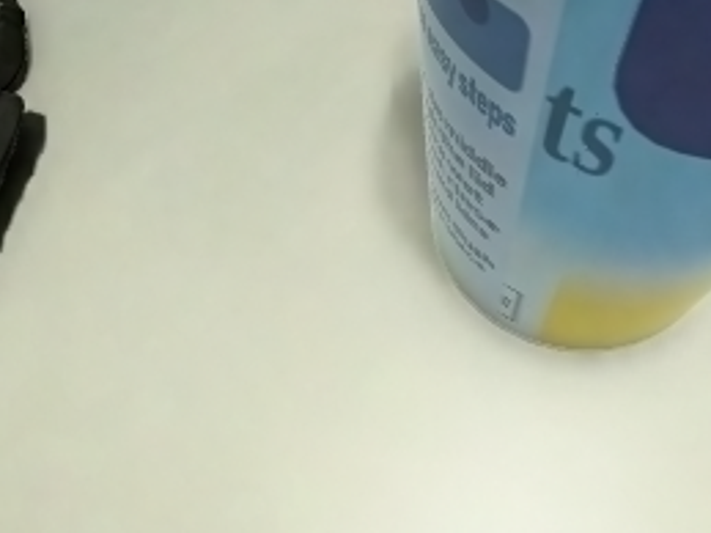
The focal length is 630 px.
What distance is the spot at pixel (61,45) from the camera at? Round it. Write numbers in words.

twelve inches

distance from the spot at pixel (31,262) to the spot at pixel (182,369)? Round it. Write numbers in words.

four inches

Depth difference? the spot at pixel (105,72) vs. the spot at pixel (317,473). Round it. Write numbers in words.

three inches

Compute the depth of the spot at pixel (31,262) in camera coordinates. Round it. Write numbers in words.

ten inches

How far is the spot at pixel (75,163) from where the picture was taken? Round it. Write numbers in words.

eleven inches

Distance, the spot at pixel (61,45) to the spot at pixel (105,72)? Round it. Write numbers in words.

two inches

